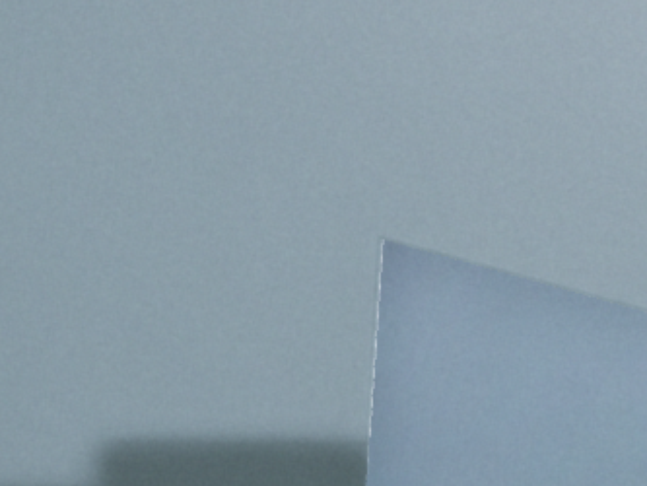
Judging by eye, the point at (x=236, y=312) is 8.9 centimeters from the camera.
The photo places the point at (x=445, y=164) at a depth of 8.4 centimeters.
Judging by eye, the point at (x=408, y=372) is 13.0 centimeters from the camera.
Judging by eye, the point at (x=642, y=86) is 8.2 centimeters from the camera.
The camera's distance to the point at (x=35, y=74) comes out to 7.8 centimeters.
